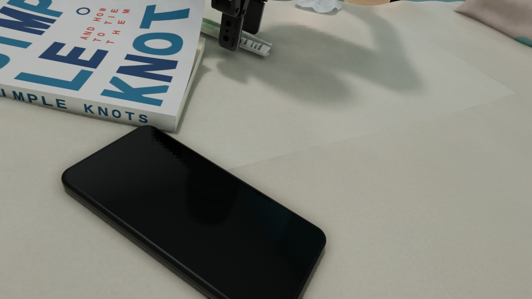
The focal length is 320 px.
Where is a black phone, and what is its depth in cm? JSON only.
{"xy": [183, 207], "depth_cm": 19.0}
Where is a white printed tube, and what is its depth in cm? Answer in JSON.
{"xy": [247, 40], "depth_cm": 36.6}
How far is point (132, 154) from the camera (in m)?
0.211
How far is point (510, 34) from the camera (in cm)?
70.5
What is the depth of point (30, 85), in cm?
22.8
